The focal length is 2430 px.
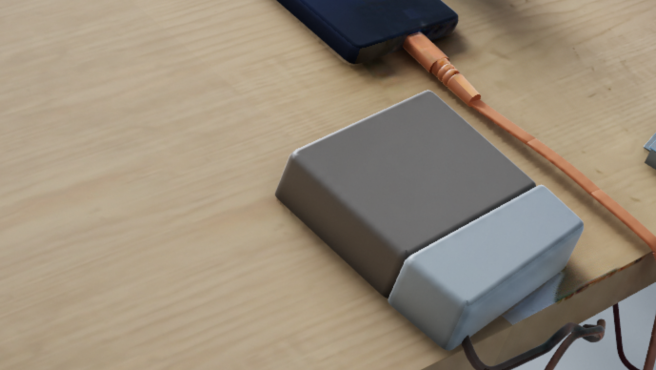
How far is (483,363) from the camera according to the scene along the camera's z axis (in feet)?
3.000

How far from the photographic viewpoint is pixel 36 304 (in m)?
0.857

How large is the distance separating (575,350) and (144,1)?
4.079 feet

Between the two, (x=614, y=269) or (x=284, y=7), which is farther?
(x=284, y=7)

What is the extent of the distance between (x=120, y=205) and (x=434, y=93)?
159 millimetres

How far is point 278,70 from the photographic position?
1027mm

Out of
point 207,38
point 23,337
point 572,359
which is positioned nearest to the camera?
point 23,337

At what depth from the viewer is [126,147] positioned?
948 millimetres

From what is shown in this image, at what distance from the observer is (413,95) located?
1.045 meters

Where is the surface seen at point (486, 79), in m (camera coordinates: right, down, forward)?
(0.070, -0.047, 1.075)

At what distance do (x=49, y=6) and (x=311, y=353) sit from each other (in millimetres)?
214

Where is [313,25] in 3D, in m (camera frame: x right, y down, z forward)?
(-0.006, -0.069, 1.057)

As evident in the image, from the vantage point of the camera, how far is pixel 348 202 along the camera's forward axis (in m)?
0.928

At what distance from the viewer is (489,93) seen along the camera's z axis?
1066 mm

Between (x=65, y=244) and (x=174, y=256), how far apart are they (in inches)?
1.67

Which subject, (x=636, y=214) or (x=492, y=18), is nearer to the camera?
(x=636, y=214)

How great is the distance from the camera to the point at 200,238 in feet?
3.010
